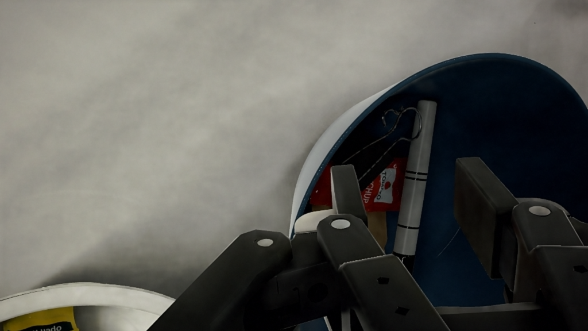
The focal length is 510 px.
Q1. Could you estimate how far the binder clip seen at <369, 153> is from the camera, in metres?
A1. 0.269 m

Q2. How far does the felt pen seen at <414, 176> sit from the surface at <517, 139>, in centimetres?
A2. 6.2 cm

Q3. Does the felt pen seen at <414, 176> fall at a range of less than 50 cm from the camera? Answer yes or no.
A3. yes

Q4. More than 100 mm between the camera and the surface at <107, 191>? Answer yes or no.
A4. yes

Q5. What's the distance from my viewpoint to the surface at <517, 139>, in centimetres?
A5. 28.1 cm

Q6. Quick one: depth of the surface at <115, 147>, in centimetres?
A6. 23.1 cm

